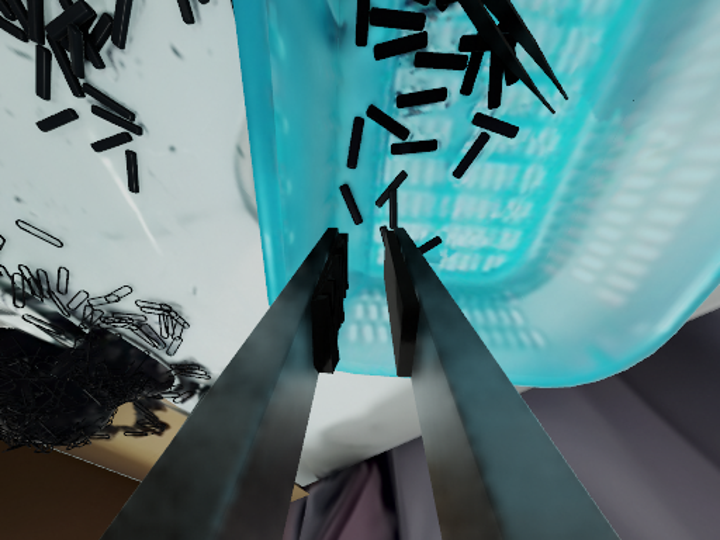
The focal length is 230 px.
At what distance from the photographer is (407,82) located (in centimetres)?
12.1

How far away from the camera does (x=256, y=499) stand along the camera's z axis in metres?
0.022

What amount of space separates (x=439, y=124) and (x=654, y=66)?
10.1cm

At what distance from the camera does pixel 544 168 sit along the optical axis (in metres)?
0.137

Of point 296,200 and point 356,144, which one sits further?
point 356,144

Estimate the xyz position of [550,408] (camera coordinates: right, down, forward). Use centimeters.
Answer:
(19.1, 13.9, 23.0)

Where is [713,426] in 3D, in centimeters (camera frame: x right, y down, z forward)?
(25.5, 11.3, 16.6)

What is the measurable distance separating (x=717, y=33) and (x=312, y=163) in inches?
6.93

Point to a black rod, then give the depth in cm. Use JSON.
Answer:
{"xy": [132, 161], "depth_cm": 14.0}

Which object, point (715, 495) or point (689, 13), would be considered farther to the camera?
point (715, 495)

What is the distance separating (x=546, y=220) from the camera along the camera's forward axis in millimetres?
151

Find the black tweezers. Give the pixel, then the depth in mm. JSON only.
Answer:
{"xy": [504, 49], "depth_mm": 101}

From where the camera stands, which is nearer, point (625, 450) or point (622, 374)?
point (625, 450)

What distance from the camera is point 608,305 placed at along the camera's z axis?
0.426 ft

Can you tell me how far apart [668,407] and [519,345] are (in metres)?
0.166

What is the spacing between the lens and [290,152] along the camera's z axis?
8.8cm

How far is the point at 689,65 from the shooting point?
0.101 metres

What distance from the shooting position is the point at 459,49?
110 millimetres

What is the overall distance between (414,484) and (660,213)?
31.3 cm
